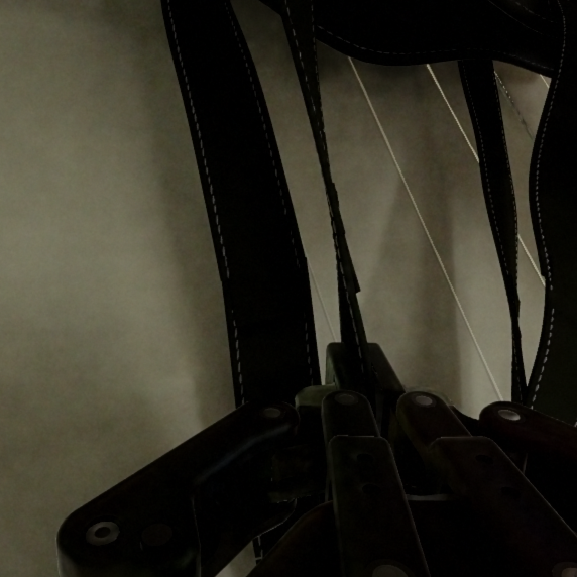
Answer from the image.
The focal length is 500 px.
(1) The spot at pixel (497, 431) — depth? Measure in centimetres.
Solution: 11.7
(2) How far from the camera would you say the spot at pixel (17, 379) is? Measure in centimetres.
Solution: 16.9
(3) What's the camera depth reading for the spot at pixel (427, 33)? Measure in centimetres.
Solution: 33.5
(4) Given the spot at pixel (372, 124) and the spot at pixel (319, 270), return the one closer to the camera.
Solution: spot at pixel (319, 270)
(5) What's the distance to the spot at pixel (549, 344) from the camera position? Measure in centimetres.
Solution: 19.6
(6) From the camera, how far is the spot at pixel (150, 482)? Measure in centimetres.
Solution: 9.2
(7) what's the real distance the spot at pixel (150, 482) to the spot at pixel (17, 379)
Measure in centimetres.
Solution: 10.3
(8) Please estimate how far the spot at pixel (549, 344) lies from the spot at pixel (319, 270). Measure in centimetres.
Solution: 10.3
